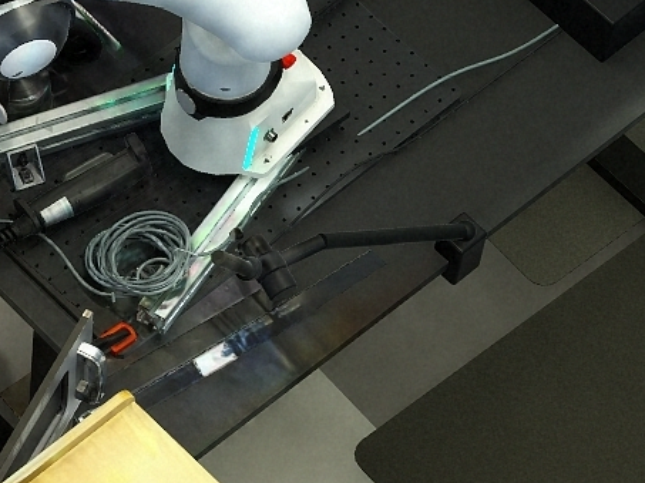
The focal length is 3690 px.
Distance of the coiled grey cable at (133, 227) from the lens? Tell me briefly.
Somewhere near 14.8 feet.

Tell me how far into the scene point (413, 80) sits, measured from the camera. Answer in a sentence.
Its depth is about 15.4 feet.

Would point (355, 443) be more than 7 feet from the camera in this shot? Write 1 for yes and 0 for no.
1

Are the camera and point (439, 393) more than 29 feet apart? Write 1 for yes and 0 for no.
0

